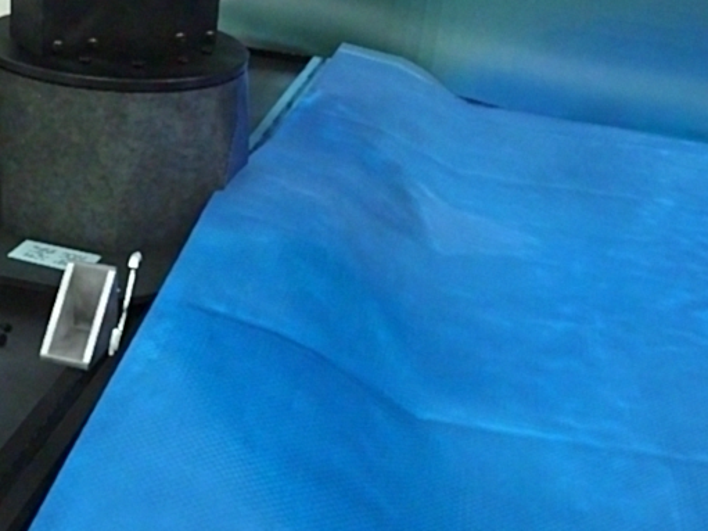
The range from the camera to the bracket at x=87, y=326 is 423 millimeters.
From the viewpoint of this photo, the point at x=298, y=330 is 433 millimeters away.
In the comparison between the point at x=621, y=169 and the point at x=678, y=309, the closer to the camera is the point at x=678, y=309.
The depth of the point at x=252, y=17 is 880 millimeters.
